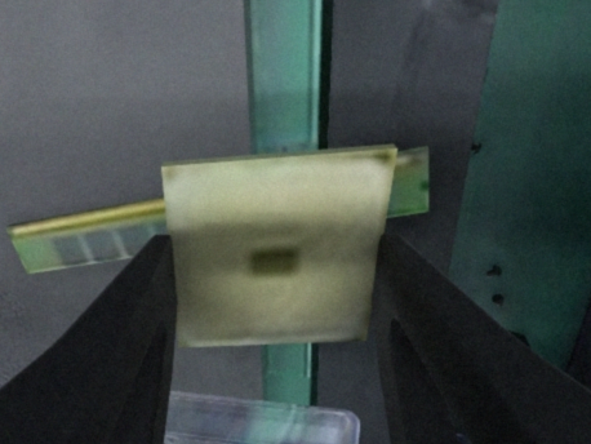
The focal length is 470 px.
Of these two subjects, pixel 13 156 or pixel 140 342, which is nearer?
pixel 140 342

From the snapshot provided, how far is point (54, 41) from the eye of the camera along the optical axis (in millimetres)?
119

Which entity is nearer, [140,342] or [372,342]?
[140,342]

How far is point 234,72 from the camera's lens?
0.390 feet

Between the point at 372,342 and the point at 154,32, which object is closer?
the point at 154,32

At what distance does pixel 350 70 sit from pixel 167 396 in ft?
0.292

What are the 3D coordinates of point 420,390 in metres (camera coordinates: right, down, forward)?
(0.020, 0.027, 0.078)

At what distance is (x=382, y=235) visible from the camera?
86 mm

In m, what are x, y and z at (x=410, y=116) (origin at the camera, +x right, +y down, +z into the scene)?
(0.030, -0.028, 0.126)

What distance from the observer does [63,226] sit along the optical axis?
14.2cm

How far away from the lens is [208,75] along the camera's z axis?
120 mm

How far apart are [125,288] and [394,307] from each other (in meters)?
0.043

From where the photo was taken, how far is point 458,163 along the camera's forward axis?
0.131 metres

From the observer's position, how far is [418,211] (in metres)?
0.129

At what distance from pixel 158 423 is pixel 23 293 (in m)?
0.112

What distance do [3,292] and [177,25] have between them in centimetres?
11.5

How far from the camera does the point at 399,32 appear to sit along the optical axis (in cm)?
11.8
